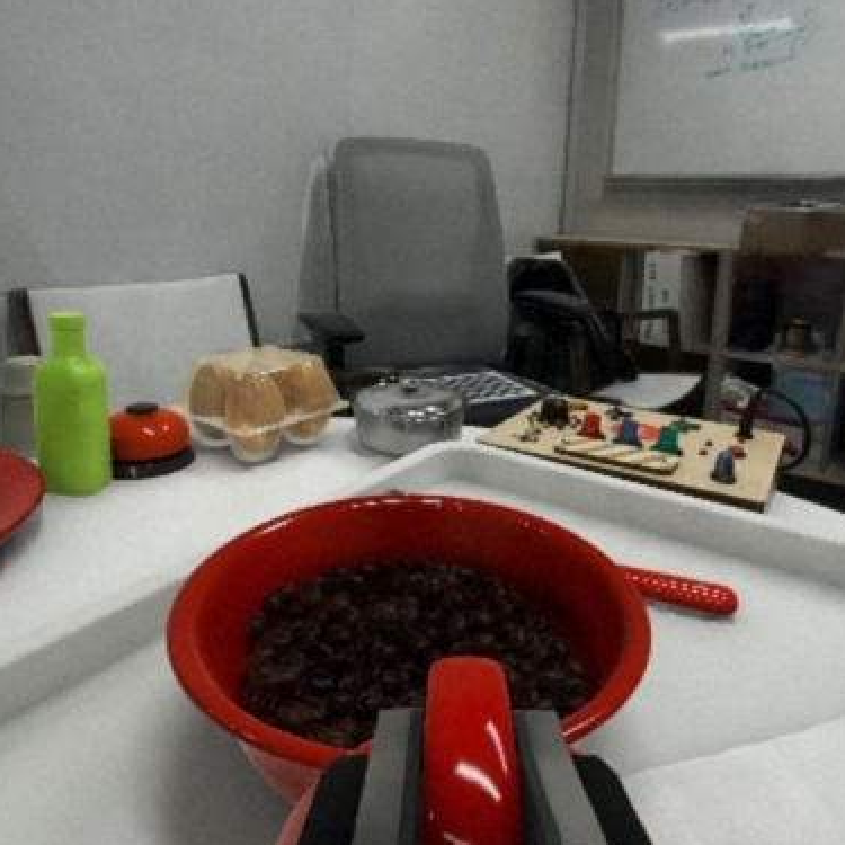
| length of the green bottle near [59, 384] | 4.7 in. |
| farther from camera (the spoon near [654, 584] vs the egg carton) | The egg carton. |
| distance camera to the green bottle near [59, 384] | 17.2 in. |
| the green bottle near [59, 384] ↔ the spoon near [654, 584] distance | 14.8 in. |
